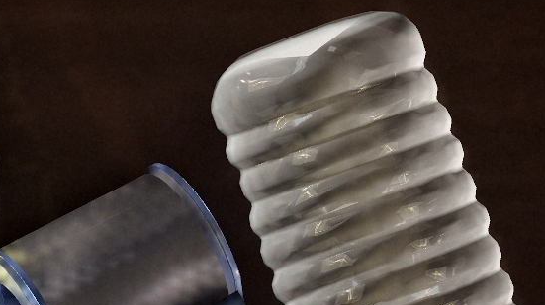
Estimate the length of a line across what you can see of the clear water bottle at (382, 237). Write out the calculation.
Actual span ~ 6.0 cm
Edge pixels: (274, 276), (480, 203)
Span in pixels = sqrt((480 - 274)**2 + (276 - 203)**2) = 219 px
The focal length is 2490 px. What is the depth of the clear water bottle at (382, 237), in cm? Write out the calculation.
Distance = focal length * actual span / span in pixels = 2490 * 6.0 / 219 = 68.2 cm
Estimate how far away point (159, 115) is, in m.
0.718
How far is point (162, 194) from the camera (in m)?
0.674
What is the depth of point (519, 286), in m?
0.746
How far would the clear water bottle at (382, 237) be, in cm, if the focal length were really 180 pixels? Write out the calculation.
Distance = focal length * actual span / span in pixels = 180 * 6.0 / 219 = 4.9 cm
